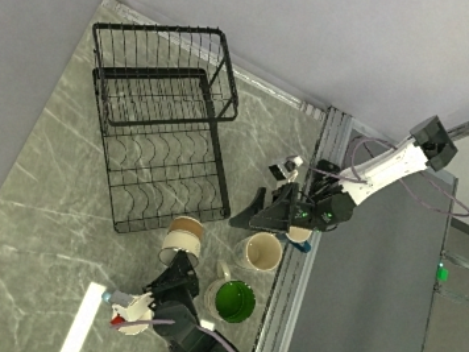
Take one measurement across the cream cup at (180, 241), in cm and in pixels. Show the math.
Actual size: about 6.7 cm
Edges: (164, 239), (199, 244)
Apparent size = sqrt((199 - 164)^2 + (244 - 239)^2) = 35 px
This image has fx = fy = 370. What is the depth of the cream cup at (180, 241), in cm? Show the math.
Depth = focal length * actual size / apparent size = 370 * 6.7 / 35 = 70.8 cm
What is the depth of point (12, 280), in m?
0.816
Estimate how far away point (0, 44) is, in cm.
61.1
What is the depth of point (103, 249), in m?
0.888
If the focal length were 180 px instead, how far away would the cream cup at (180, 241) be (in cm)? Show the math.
Depth = focal length * actual size / apparent size = 180 * 6.7 / 35 = 34.5 cm
